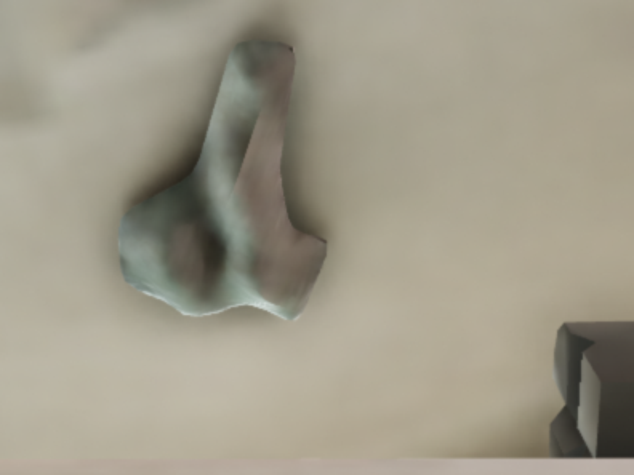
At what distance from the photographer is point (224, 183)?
0.13 m

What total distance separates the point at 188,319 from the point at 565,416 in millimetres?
48

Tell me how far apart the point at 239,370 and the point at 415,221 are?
27 mm

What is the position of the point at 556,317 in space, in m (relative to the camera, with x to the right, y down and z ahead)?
(0.027, 0.009, 0.146)

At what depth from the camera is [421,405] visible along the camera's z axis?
150 millimetres

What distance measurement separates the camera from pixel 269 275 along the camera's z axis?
135 millimetres

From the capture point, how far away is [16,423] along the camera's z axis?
15.1 cm

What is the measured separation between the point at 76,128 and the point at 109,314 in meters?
0.02

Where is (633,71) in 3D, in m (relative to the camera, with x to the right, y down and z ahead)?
(0.033, -0.017, 0.135)

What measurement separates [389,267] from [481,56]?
0.084 feet

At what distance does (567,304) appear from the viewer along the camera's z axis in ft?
0.48

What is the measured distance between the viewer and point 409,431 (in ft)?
0.50

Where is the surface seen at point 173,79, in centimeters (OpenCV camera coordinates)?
(-1.5, -1.6, 13.5)

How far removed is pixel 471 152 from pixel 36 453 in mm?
62

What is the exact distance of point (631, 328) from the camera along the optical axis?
11.0 cm

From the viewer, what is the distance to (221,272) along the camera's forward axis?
0.14 m

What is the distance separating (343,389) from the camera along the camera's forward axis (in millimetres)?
150

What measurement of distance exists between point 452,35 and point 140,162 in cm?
3.5
